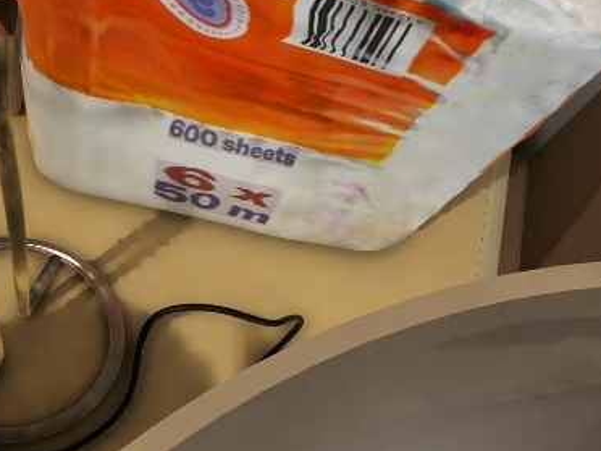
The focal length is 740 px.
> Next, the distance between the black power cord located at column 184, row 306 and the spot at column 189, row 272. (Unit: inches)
2.4
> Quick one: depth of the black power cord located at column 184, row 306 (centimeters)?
48.5
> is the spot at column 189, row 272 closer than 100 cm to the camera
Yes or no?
Yes
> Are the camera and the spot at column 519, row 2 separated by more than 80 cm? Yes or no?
No
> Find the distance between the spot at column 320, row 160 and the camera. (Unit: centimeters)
46.5
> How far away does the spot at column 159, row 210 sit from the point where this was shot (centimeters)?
55.5
